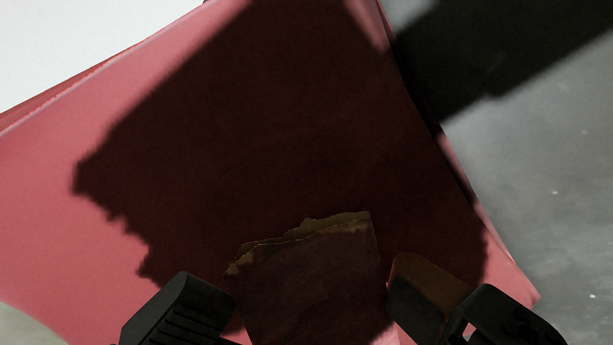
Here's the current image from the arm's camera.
range to the spot at pixel (x=375, y=247) (metres)	0.106
range to the spot at pixel (x=491, y=199) (metres)	0.136
range to the spot at pixel (x=30, y=11) (metres)	0.195
range to the spot at pixel (x=255, y=243) (metres)	0.102
range to the spot at pixel (x=354, y=100) (metres)	0.117
